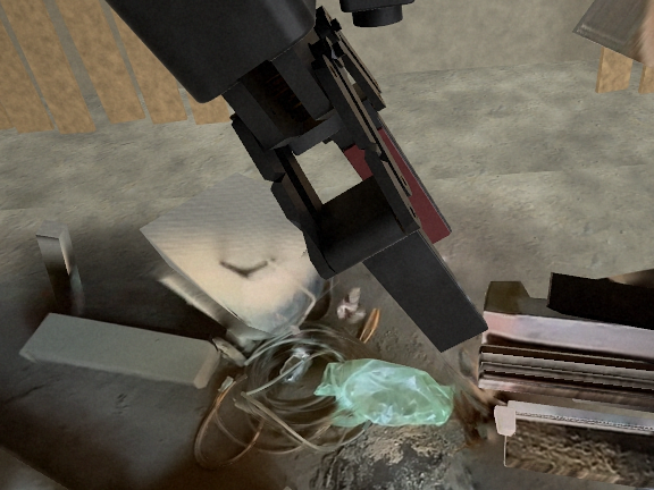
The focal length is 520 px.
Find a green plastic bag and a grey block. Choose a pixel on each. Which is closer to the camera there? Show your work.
Green plastic bag: pixel (402, 404), depth ≈ 143.0 cm
Grey block: pixel (77, 336), depth ≈ 160.0 cm
Comparison: 143.0 < 160.0
Closer to the camera: green plastic bag
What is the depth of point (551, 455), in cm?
33.9
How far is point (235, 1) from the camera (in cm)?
12.5
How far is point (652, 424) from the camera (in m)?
0.343
